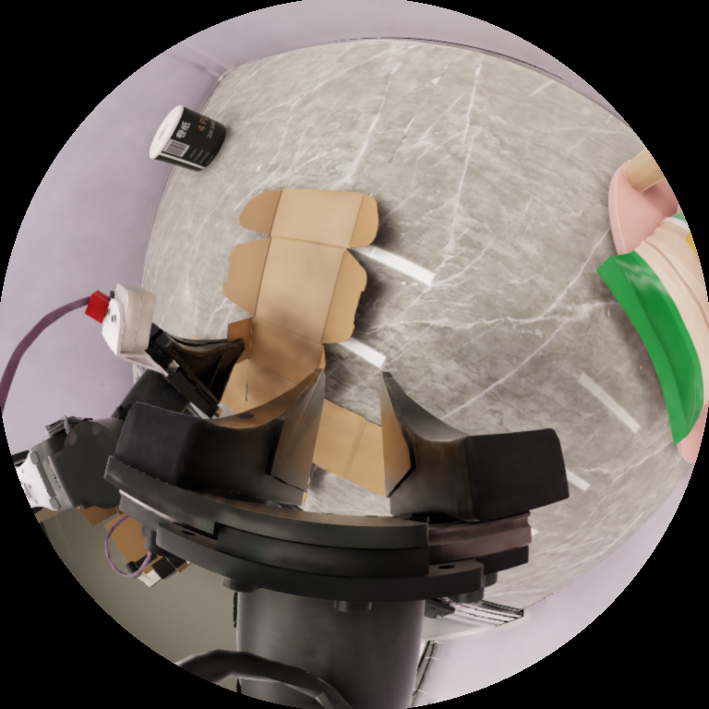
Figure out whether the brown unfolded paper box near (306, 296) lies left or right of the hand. Easy: left.
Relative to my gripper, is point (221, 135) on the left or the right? left
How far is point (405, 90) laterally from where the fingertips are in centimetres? 4.4 centimeters right to line up with point (405, 90).
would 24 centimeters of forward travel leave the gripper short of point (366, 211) no
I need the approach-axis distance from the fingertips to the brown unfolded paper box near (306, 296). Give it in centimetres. 11.4 centimeters from the fingertips.
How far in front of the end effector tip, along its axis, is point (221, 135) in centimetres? Approx. 34.9 centimeters.
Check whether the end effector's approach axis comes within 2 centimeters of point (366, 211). no
